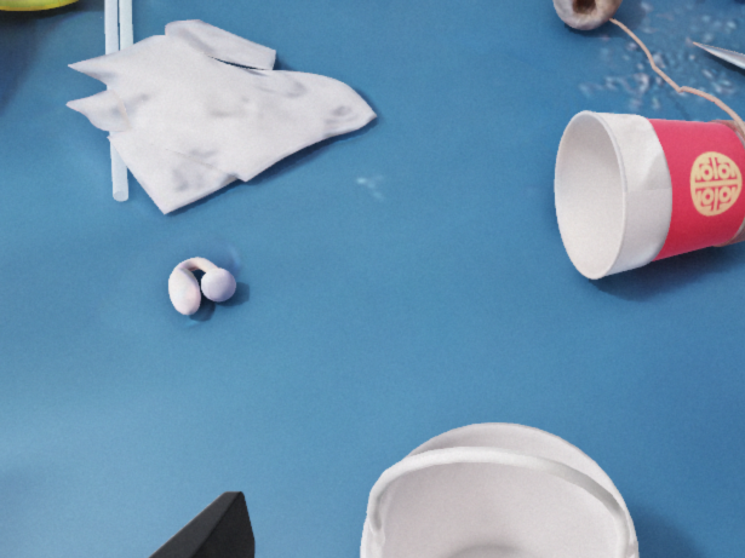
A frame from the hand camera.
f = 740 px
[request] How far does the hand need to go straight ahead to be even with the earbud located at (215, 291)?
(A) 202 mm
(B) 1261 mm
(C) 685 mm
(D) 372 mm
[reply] A
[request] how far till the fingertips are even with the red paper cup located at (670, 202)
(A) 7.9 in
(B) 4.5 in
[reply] A
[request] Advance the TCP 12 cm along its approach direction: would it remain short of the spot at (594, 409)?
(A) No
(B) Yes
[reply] B
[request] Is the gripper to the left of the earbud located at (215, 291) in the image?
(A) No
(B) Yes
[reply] A
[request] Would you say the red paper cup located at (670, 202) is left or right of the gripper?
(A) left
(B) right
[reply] B
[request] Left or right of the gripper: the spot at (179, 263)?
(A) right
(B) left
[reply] B
